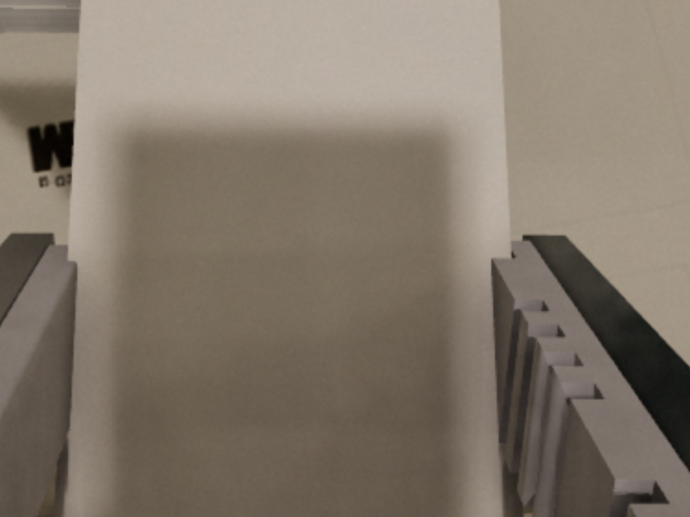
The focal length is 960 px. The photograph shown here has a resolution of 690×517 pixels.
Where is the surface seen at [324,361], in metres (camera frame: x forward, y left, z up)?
(0.074, 0.002, -0.008)

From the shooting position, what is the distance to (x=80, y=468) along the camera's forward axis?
7.1 centimetres

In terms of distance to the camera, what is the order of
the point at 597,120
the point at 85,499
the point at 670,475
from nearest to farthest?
the point at 670,475 → the point at 85,499 → the point at 597,120

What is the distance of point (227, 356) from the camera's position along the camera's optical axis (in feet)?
0.243

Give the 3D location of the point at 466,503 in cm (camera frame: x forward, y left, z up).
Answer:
(7.3, -0.9, -1.8)

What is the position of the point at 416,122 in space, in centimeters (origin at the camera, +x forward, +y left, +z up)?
(7.9, -0.6, 1.1)

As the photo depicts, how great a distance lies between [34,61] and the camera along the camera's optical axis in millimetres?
219

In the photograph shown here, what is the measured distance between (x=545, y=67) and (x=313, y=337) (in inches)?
6.67

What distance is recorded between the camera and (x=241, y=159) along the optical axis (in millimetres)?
78

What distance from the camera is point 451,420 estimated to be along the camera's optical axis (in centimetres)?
7.4

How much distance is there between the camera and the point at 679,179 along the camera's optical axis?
0.741 ft

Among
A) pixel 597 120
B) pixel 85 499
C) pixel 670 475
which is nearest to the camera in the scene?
pixel 670 475

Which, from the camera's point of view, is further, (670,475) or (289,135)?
(289,135)

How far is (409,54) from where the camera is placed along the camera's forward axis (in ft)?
0.265

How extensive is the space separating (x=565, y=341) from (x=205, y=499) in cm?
2.9

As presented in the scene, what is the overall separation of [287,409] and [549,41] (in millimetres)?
177

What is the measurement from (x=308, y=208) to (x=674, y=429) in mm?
34

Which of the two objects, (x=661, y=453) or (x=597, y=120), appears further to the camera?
(x=597, y=120)

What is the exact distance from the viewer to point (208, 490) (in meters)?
0.072

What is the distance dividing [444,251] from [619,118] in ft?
0.536

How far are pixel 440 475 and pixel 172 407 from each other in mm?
21

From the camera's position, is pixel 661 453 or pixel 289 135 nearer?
pixel 661 453

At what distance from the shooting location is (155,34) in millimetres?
80
